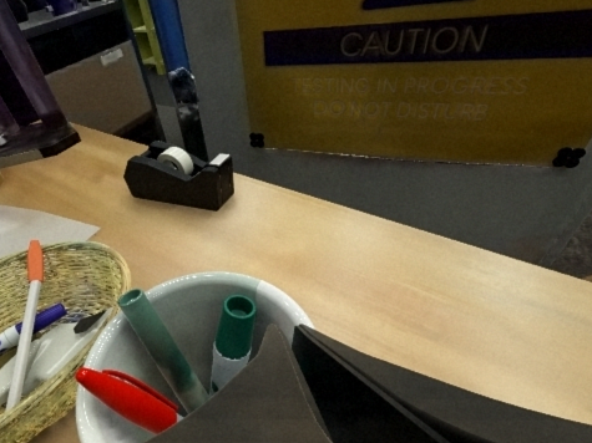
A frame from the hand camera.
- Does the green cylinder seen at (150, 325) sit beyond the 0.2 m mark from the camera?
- no
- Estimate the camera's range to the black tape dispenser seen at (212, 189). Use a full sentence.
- The estimated depth of the black tape dispenser seen at (212, 189) from the camera is 0.390 m.
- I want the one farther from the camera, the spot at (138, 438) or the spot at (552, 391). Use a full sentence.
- In this photo, of the spot at (138, 438) and the spot at (552, 391), the more distant one is the spot at (552, 391).
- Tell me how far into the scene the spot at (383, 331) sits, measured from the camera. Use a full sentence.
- The range from the camera to the spot at (383, 331) is 0.278 m.
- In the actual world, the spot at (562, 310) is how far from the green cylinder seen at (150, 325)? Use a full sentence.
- The direct distance between the spot at (562, 310) and the green cylinder seen at (150, 325) works out to 0.323 m.
